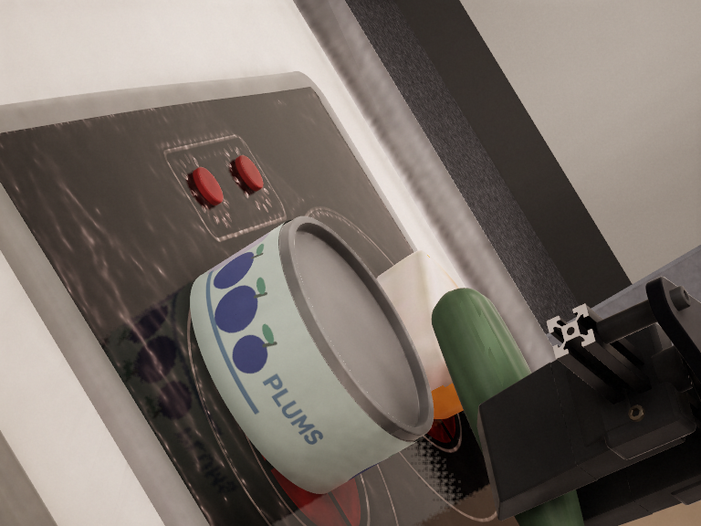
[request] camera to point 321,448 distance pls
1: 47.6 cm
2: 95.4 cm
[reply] 1
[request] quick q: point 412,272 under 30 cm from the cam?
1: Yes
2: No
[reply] 2
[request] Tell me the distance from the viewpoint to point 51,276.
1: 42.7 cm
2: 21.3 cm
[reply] 1
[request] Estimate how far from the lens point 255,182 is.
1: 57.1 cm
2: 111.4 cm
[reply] 1
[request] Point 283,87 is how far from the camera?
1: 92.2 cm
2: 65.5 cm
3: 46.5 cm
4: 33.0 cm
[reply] 2
